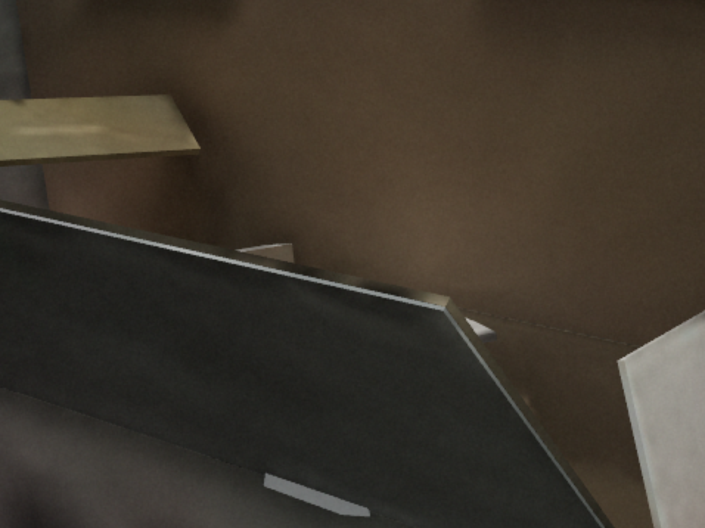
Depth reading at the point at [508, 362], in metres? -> 0.554 metres
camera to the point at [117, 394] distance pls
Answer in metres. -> 0.421 metres
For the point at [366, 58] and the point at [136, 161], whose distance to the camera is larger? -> The point at [136, 161]
